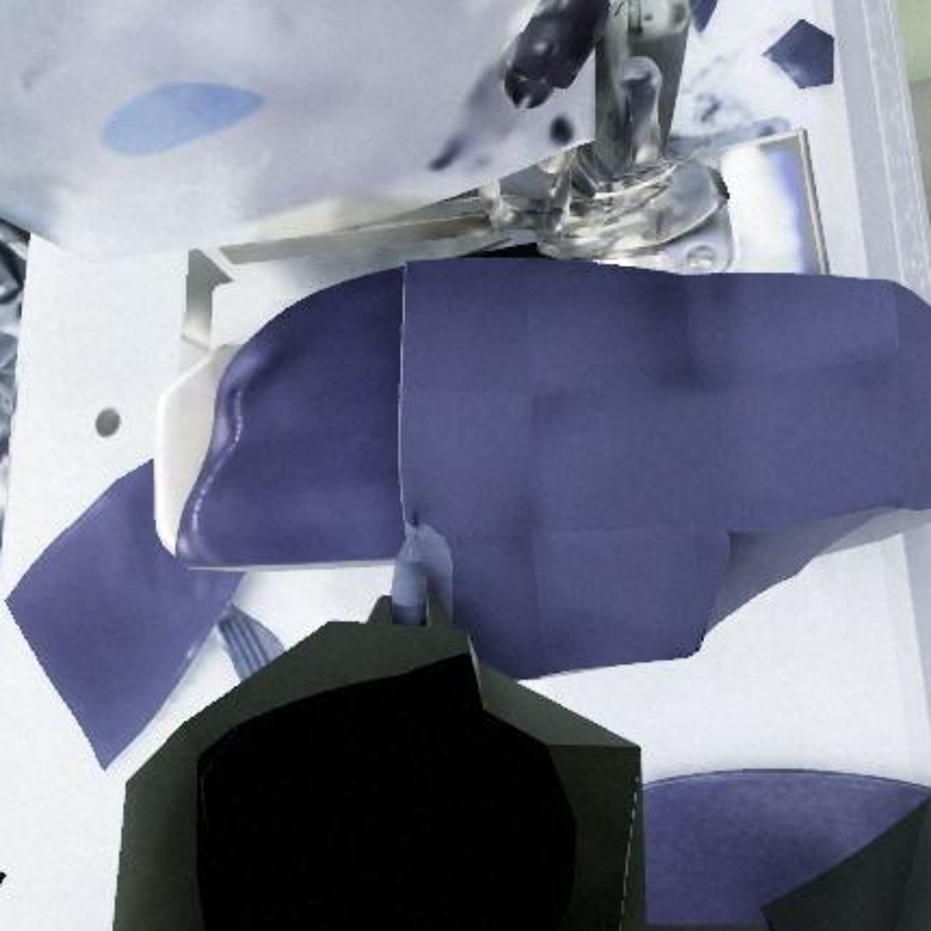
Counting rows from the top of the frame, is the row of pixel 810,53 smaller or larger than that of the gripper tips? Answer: smaller
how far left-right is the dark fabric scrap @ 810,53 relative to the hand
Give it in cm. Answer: 18.8 centimetres to the right
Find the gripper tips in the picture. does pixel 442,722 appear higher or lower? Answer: lower
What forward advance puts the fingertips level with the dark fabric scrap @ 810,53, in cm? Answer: about 24.8 centimetres
